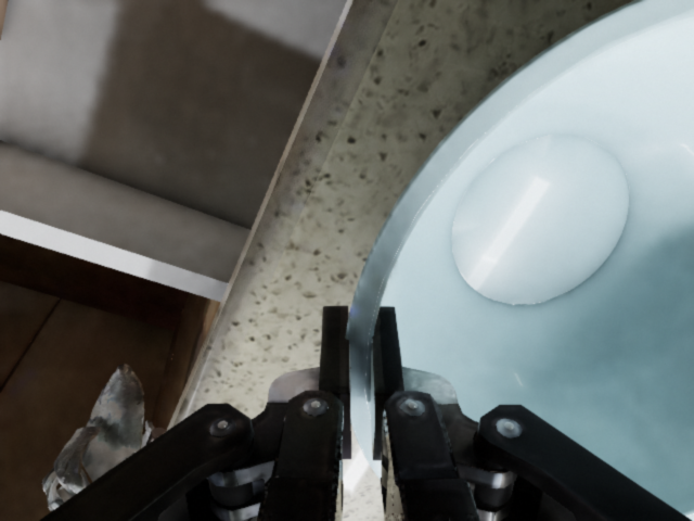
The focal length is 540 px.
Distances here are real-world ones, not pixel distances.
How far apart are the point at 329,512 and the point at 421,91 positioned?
151 millimetres

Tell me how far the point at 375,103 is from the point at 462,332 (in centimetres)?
10.1

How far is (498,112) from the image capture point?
0.371ft

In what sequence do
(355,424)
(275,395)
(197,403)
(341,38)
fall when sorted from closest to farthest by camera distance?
(275,395) < (355,424) < (341,38) < (197,403)

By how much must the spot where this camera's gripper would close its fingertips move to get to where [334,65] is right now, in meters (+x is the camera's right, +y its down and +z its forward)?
(-0.008, -0.090, 0.033)

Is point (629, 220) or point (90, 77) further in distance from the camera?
point (90, 77)

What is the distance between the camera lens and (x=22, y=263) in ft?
3.62

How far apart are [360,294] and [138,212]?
213 mm

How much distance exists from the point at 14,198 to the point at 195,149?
10.0cm

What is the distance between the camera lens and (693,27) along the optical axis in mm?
136

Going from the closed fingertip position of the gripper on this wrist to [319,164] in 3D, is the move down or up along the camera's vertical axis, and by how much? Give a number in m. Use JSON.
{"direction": "up", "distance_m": 0.057}

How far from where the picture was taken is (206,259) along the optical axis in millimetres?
289

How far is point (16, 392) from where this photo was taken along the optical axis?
0.81 m

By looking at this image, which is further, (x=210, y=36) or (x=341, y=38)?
(x=210, y=36)

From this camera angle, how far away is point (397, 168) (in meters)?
0.20

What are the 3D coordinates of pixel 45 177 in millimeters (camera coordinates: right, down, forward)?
(-163, -45, 288)

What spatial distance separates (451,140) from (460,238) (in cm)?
10.8

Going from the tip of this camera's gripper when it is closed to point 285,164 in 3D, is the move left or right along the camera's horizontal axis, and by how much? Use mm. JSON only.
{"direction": "left", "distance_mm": 27}

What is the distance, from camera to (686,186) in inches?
8.19

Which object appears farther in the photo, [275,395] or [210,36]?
[210,36]

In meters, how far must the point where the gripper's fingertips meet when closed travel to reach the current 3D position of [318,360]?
0.09

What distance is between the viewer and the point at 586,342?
236mm

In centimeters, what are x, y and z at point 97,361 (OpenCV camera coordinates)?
(-43.6, 17.7, 93.4)

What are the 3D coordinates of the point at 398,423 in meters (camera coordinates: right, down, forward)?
(0.010, 0.032, 0.106)

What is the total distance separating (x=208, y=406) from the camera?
110 mm

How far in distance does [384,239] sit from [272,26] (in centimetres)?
21.8

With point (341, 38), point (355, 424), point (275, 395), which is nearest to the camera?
point (275, 395)
